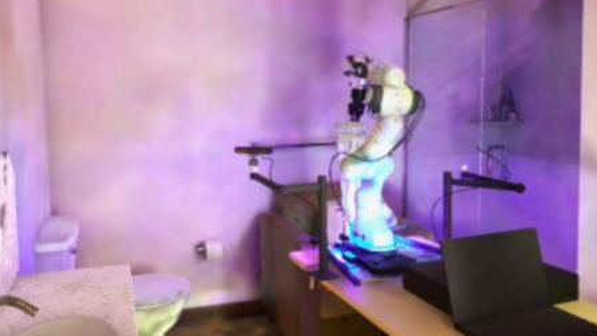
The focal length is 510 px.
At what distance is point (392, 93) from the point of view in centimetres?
207.4

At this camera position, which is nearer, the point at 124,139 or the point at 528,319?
the point at 528,319

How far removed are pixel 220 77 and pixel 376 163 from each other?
1293 millimetres

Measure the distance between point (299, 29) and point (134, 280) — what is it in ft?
5.991

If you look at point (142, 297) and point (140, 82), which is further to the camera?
point (140, 82)

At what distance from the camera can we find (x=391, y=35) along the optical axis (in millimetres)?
3476

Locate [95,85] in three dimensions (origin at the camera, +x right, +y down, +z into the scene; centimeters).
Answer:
(-119.7, -48.1, 283.2)

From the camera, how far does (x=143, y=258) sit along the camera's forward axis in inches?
121.46

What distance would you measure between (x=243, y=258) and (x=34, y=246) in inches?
55.11

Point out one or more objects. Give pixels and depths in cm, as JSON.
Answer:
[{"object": "laptop", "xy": [506, 323], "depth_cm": 159.7}]

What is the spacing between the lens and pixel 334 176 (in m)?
3.472

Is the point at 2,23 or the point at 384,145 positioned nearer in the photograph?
the point at 2,23

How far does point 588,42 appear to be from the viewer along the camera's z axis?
202.5 centimetres

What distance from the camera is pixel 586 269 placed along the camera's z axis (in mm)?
2147

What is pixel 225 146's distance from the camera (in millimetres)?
3171

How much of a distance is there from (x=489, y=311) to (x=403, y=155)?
2.055 meters

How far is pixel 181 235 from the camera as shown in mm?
3150

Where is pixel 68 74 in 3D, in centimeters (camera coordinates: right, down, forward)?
(-133.6, -53.6, 276.9)
